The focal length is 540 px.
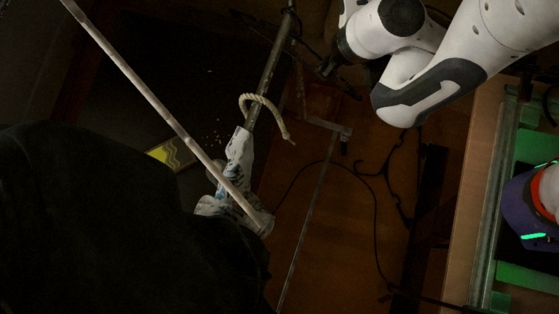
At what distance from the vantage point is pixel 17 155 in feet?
1.561

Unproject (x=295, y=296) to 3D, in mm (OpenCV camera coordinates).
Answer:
(54, 481, 1850)

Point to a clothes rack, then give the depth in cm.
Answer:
(293, 115), 187.5 cm

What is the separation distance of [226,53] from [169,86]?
19.3cm

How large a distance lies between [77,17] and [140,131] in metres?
1.204

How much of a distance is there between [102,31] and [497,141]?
63.39 inches

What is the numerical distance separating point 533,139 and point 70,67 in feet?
5.605

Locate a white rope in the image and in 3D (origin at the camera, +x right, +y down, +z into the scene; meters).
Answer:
(244, 110), at (-0.076, -0.103, 1.179)

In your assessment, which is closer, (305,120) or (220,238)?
(220,238)

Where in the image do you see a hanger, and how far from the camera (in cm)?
(385, 174), 193.0 cm

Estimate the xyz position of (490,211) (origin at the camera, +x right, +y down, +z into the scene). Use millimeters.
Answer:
(440, 115, 1126)

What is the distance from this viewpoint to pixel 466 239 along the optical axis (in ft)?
3.773

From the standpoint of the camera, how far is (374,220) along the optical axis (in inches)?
74.39

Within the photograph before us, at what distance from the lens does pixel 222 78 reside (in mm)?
1577

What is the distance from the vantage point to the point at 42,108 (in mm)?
2013

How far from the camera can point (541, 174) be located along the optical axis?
0.965m

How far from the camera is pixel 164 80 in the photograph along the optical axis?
1589 mm

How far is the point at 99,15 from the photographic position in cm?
217.4

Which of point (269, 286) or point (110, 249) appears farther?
point (269, 286)

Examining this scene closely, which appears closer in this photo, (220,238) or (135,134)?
(220,238)
